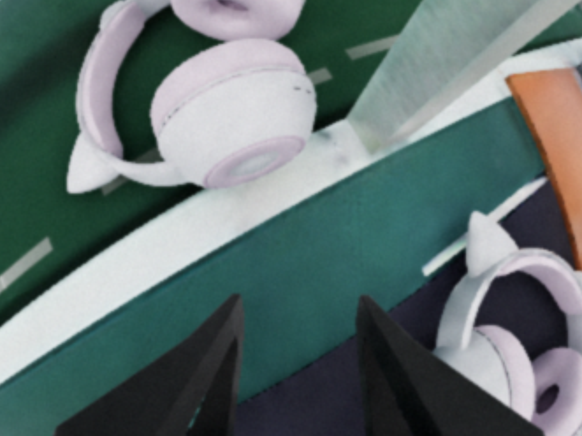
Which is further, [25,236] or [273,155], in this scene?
[25,236]

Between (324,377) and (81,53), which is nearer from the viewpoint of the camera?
(324,377)

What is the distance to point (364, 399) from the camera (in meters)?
0.088

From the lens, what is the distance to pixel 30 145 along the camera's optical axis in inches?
8.34

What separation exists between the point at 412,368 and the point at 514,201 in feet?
0.857

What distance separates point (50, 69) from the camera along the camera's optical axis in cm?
22.3

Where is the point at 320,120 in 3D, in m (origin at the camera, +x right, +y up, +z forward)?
(0.023, 0.076, 0.239)

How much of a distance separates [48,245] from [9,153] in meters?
0.103

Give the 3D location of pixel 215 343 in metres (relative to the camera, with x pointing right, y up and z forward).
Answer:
(-0.019, -0.031, 0.073)

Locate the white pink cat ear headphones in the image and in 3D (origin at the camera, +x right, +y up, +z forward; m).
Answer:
(211, 134), at (-0.039, 0.041, 0.151)

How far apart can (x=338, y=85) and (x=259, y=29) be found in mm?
79

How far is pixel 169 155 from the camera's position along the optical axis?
0.166 meters

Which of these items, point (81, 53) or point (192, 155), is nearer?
point (192, 155)

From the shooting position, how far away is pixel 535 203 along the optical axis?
0.246 m

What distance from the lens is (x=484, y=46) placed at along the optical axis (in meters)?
0.096

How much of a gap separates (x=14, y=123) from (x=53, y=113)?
0.164ft

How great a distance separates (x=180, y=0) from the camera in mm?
188

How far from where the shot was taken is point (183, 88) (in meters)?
0.150
